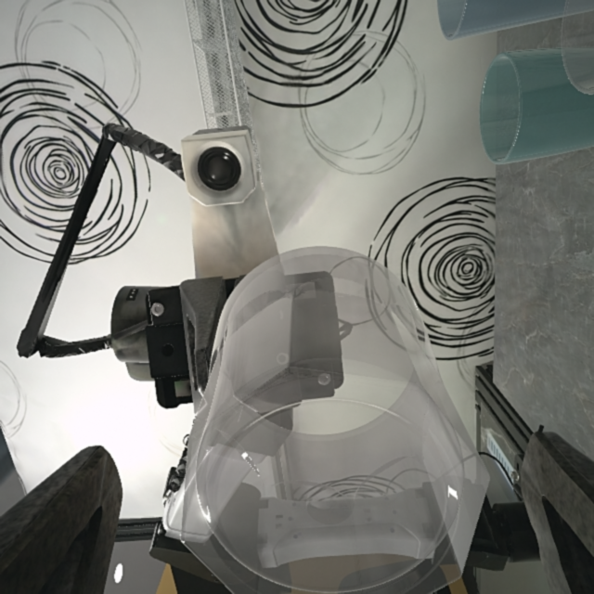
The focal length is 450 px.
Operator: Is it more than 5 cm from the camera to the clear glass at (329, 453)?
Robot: Yep
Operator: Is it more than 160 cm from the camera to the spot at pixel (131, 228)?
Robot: Nope
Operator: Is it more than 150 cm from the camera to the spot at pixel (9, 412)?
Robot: Nope
